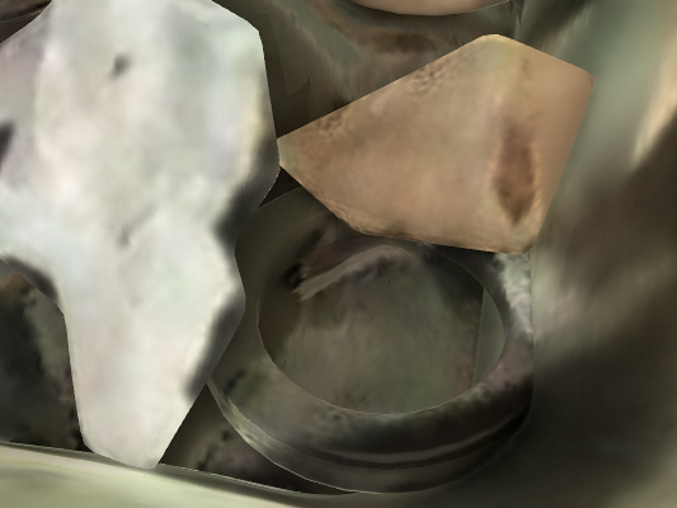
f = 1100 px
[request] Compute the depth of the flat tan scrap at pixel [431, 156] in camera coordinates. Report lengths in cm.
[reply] 23.5
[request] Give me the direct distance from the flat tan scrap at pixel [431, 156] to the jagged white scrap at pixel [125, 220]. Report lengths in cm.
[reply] 6.6
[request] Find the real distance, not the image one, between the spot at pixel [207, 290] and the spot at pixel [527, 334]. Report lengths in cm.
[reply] 6.7
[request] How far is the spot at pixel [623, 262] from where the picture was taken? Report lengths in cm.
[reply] 19.6
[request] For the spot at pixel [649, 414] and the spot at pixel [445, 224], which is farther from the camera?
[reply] spot at pixel [445, 224]
